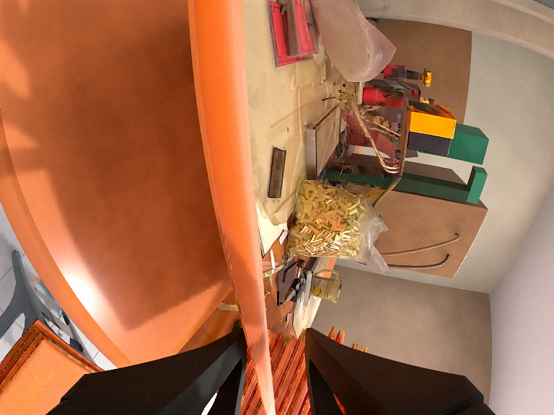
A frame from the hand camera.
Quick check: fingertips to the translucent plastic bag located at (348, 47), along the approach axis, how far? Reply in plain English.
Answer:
I'd say 21.4 centimetres.
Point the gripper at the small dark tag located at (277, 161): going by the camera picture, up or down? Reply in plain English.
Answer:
That's a move up.
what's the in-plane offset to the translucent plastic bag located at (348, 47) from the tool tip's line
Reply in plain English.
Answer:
Move 10.4 centimetres to the right and 27.4 centimetres up.
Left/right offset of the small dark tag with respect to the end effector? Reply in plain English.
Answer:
Best guess: 0.1 centimetres to the right.
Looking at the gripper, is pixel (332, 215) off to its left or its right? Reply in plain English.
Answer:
My answer: right.
